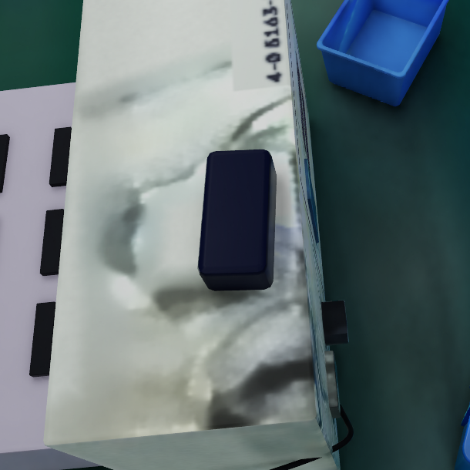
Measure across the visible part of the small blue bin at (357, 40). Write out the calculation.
Physical size ≈ 12.6 cm
Edges: (340, 6), (426, 55)
Size in pixels = √((426 − 340)² + (55 − 6)²) = 99 px
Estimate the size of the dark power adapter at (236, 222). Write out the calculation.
Physical size ≈ 9.7 cm
Edges: (234, 290), (239, 150)
Size in pixels = √((239 − 234)² + (290 − 150)²) = 140 px
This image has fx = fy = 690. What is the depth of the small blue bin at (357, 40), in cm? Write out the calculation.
Depth = focal length × physical size / size in pixels = 690 × 12.6 / 99 = 87.8 cm
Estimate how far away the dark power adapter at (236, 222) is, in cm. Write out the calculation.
Depth = focal length × physical size / size in pixels = 690 × 9.7 / 140 = 47.8 cm
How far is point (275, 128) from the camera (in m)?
0.516
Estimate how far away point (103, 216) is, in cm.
49.6
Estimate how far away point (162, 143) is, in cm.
51.9
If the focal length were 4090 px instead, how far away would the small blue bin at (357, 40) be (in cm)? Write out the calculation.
Depth = focal length × physical size / size in pixels = 4090 × 12.6 / 99 = 520.5 cm
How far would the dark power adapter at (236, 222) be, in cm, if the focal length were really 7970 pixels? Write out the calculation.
Depth = focal length × physical size / size in pixels = 7970 × 9.7 / 140 = 552.2 cm
